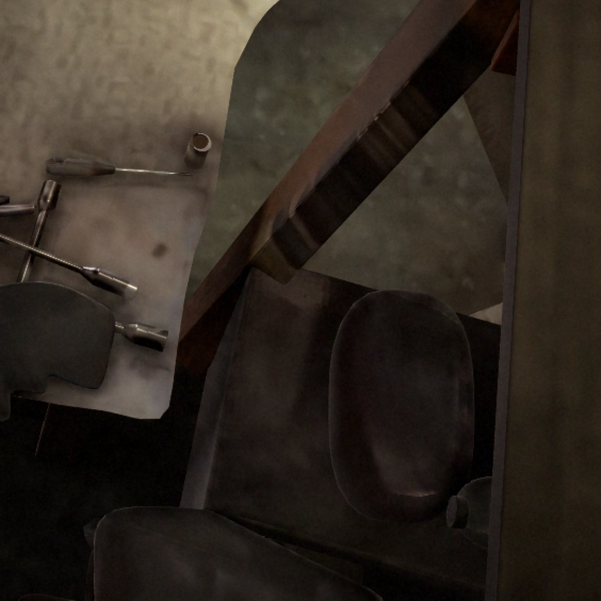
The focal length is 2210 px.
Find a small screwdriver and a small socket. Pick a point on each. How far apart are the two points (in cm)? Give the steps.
Small screwdriver: at (58, 165), depth ≈ 182.9 cm
Small socket: at (191, 160), depth ≈ 185.9 cm
Offset across the image ≈ 10.8 cm
Depth offset = 185.9 - 182.9 = 3.0 cm
Total distance = sqrt(offset across the image^2 + depth offset^2) = sqrt(10.8^2 + 3.0^2) = 11.2 cm
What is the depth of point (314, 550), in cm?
185.6
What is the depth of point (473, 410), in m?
1.84
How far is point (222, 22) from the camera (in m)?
1.94
